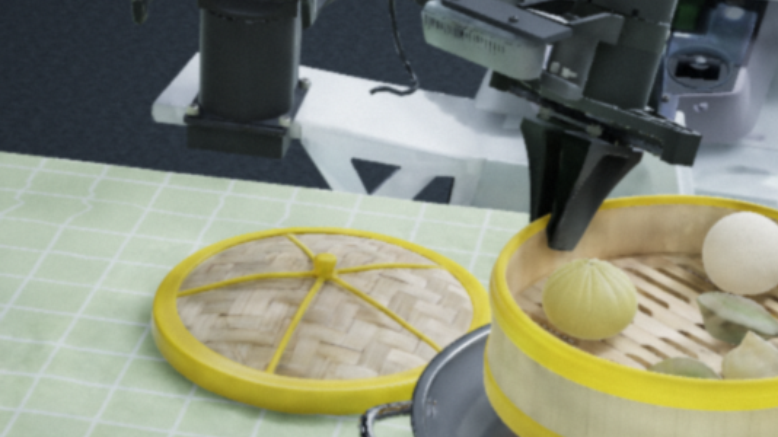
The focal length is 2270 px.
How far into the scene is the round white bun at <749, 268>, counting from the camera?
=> approximately 4.2ft
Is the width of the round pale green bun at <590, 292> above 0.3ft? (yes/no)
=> no
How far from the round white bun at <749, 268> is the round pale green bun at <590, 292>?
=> approximately 0.4ft
